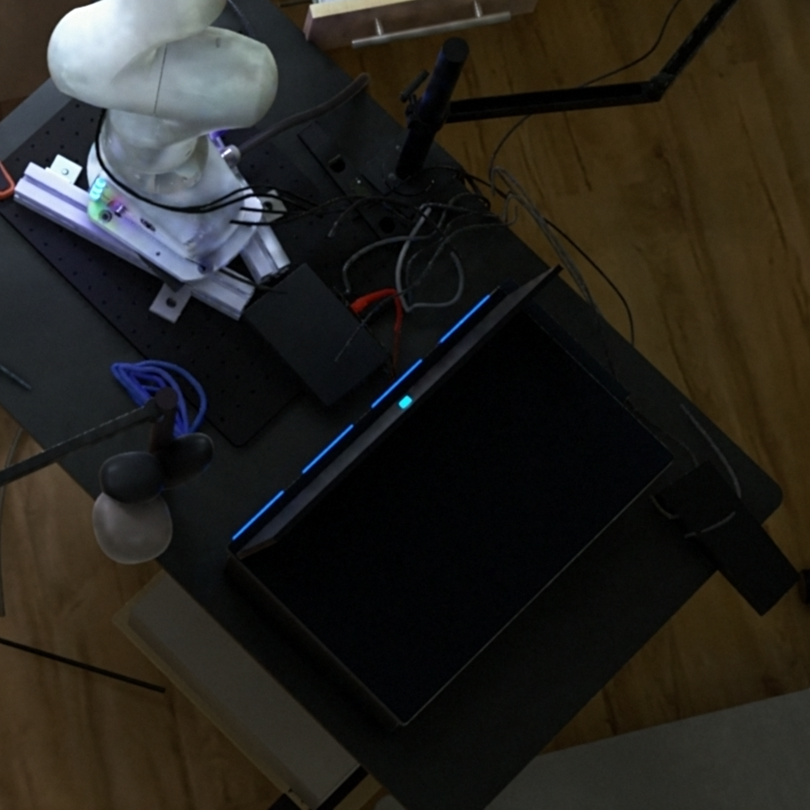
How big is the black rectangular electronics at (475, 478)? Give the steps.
True span ≈ 45.6 cm
Opposite edges: (312, 638), (586, 370)
Span in pixels = √((586 − 312)² + (638 − 370)²) = 383 px
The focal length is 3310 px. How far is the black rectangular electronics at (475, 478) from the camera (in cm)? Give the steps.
Distance = focal length × true span / span in pixels = 3310 × 45.6 / 383 = 394.1 cm
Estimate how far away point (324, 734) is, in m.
4.40
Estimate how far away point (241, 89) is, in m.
3.62
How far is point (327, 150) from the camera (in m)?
4.08
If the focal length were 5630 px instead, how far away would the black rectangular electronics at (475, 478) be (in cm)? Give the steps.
Distance = focal length × true span / span in pixels = 5630 × 45.6 / 383 = 670.3 cm
